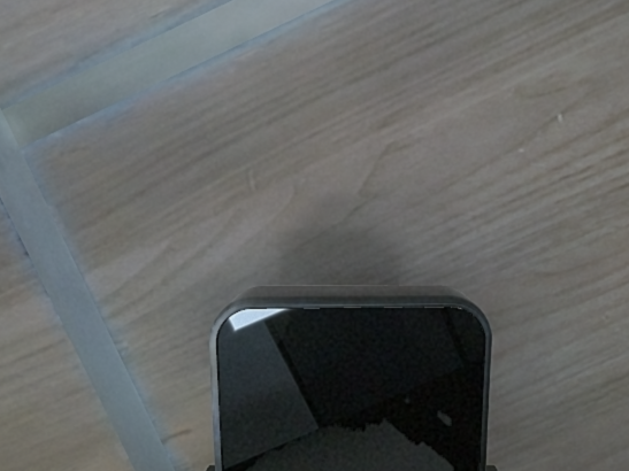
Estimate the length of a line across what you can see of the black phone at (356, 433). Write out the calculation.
Real size ≈ 7.8 cm
Edge pixels: (213, 433), (487, 433)
Size in pixels = 487 − 213 = 274 px
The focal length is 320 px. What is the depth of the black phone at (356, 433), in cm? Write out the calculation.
Distance from the camera = focal length × real size / size in pixels = 320 × 7.8 / 274 = 9.1 cm
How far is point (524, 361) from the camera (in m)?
0.153
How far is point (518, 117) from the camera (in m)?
0.143
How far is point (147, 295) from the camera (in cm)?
14.8
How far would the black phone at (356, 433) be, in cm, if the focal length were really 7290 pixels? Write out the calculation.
Distance from the camera = focal length × real size / size in pixels = 7290 × 7.8 / 274 = 207.5 cm
